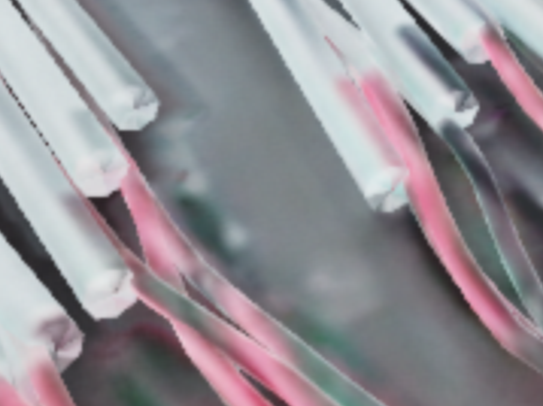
> Please tell me the depth of point (371, 98) as seen from the camera.
About 14.3 centimeters.
> Report the depth value at point (347, 110).
About 13.9 centimeters.
> Compute the depth of point (10, 162) in camera coordinates.
About 13.6 centimeters.
> Taking point (138, 386) as the closer one, how much farther is point (265, 43)?
About 3.8 centimeters.
> I want to know how far point (483, 289) is from the camera.
About 11.9 centimeters.
> What's the camera's distance to point (323, 10)?
About 15.6 centimeters.
